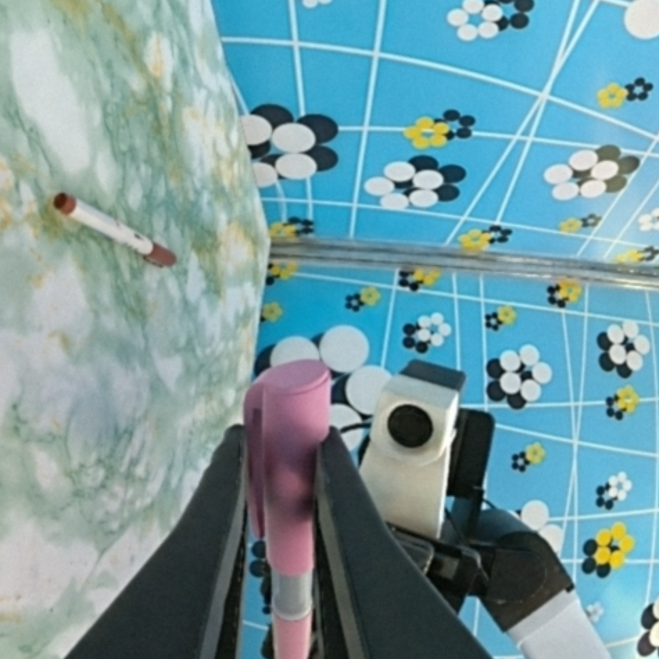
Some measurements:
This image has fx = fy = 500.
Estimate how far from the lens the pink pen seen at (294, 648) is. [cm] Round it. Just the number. 13
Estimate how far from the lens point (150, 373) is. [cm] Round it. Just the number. 34
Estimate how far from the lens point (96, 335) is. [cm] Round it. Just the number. 26
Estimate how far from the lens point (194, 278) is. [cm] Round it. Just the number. 42
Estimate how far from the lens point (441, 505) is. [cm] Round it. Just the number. 23
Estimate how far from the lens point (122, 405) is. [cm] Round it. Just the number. 29
